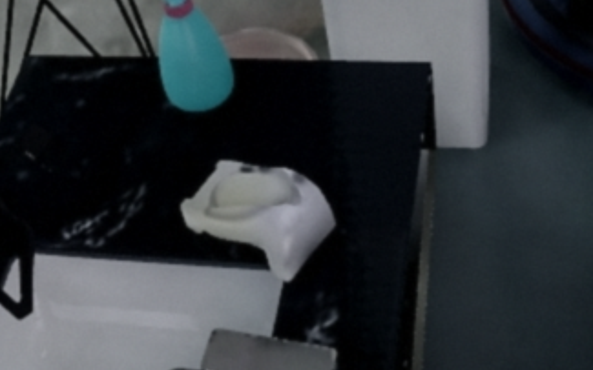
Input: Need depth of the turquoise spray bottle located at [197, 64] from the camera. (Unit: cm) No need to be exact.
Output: 124 cm
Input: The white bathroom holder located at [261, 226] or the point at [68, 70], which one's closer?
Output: The white bathroom holder located at [261, 226]
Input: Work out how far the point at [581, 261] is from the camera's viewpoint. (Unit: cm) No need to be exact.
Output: 175 cm
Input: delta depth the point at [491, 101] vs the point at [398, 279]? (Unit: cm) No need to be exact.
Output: 86 cm
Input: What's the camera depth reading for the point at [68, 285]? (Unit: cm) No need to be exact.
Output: 123 cm
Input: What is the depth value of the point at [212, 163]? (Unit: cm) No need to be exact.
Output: 124 cm
